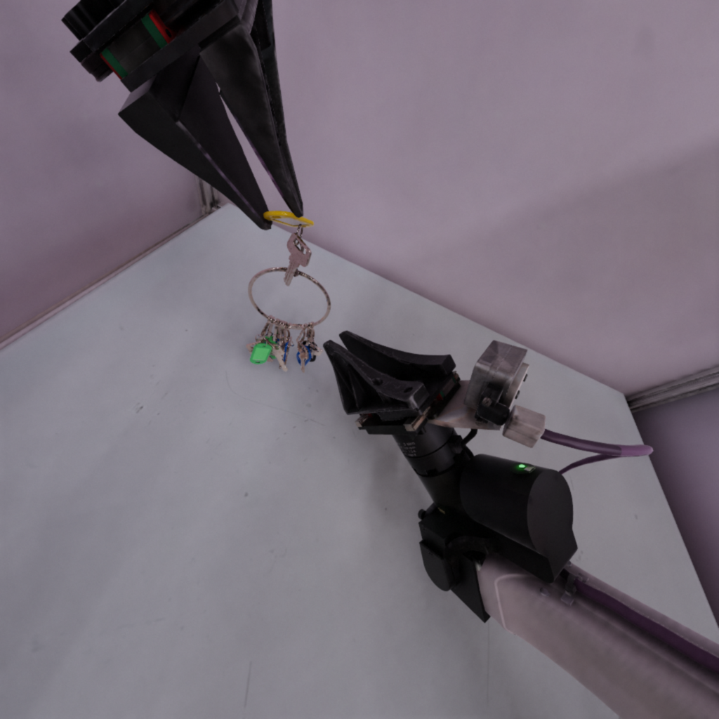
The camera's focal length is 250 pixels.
How far back from the lens is the metal keyring at 279,330?
about 30.2 cm

Does the point at 325,409 sit beyond the 28 cm mark from the camera?
yes

The point at 216,429 is how far from the camera?
about 32.7 cm

